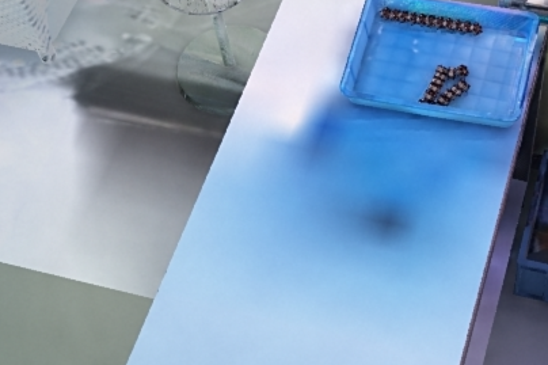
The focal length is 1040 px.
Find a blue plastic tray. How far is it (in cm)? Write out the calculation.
Pixel: (381, 80)
Opposite edges: (351, 43), (530, 71)
Size in pixels = sqrt((530 - 351)^2 + (71 - 43)^2) = 181 px
Real size ≈ 38.4 cm
Depth = focal length * real size / size in pixels = 1040 * 38.4 / 181 = 220.6 cm
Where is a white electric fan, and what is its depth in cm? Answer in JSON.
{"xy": [221, 76], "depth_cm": 309.9}
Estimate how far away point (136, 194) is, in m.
2.931
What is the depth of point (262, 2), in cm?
328.2
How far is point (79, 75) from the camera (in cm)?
315.3
